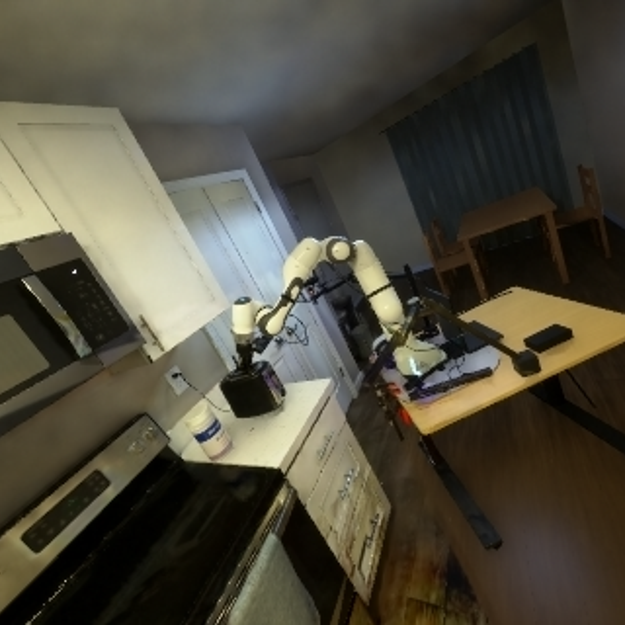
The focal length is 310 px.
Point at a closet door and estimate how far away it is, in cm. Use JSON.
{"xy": [258, 245], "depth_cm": 225.4}
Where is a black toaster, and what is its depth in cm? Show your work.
Position in the image: (249, 399)
Opposite edges: (228, 404), (277, 376)
Span in pixels = √((277 - 228)² + (404 - 376)²) = 56 px
Physical span ≈ 24.2 cm
Distance from the camera = focal length × physical span / span in pixels = 310 × 24.2 / 56 = 134.0 cm
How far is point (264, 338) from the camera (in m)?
1.32
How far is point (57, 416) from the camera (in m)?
1.15
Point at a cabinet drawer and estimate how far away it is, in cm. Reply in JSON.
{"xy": [338, 473], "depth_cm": 135.1}
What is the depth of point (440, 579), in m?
1.36
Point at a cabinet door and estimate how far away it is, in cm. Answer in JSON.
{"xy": [151, 276], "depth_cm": 120.8}
